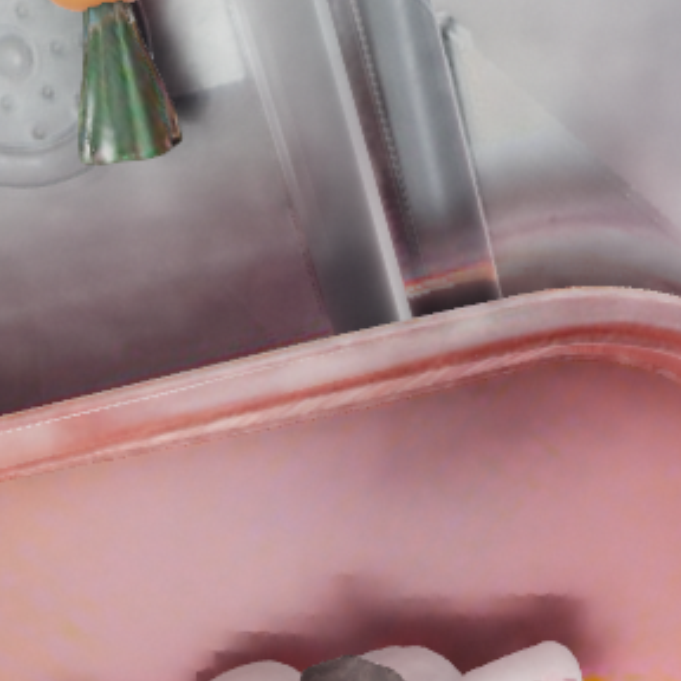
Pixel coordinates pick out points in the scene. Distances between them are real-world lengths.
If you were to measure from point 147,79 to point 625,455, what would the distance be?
0.12 metres

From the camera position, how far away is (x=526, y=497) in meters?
0.21

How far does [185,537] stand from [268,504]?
0.02 meters

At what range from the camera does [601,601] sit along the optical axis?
0.22 meters

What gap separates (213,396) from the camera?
18.9 cm

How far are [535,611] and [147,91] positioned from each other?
0.433ft

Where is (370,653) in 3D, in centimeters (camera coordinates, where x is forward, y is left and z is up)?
(22.4, -0.6, -6.2)

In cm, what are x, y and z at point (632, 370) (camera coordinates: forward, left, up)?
(20.4, -5.5, -0.5)

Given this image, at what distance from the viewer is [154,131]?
0.23 m

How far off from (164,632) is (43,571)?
27 mm

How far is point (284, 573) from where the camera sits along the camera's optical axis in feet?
0.72

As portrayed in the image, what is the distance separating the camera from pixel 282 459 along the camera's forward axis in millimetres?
211

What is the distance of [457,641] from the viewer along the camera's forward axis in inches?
8.96

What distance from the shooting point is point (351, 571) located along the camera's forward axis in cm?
22.1

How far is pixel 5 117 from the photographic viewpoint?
24.9cm

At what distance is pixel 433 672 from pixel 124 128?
123mm

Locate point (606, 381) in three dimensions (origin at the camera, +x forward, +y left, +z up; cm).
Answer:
(20.5, -5.0, -0.8)

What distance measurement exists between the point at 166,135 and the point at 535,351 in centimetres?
9.1
